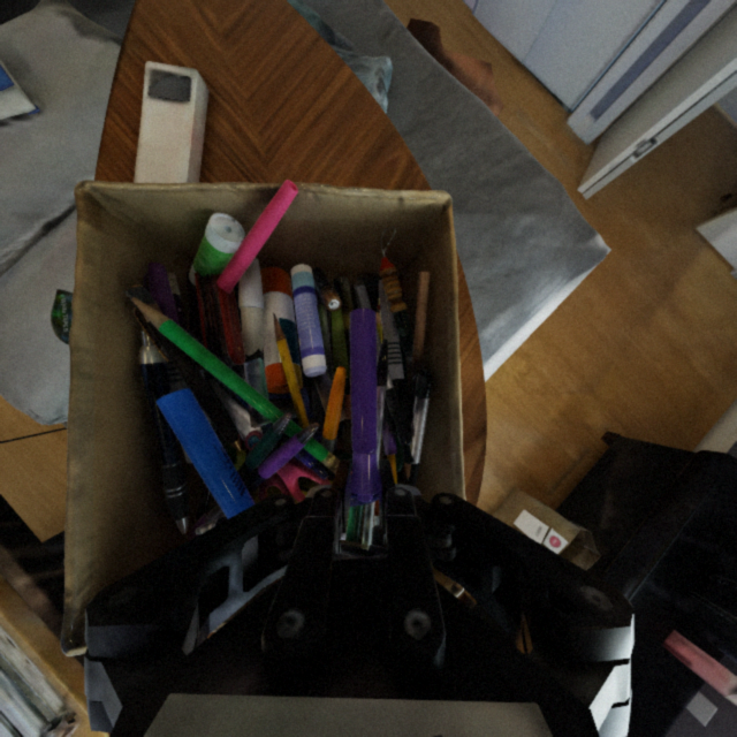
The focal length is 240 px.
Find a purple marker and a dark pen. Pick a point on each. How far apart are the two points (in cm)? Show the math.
Purple marker: pixel (362, 346), depth: about 15.5 cm
Dark pen: pixel (176, 487), depth: about 16.1 cm
Gap in the image plane: about 15.6 cm
Depth gap = 16.1 - 15.5 = 0.6 cm
Distance = sqrt(gap in the image plane^2 + depth gap^2) = sqrt(15.6^2 + 0.6^2) = 15.6 cm
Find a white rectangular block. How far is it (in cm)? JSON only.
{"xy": [168, 133], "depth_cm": 21.5}
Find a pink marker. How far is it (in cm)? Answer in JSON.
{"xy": [230, 276], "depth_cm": 16.7}
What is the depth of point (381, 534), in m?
0.166
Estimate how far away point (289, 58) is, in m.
0.245
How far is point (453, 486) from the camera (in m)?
0.142
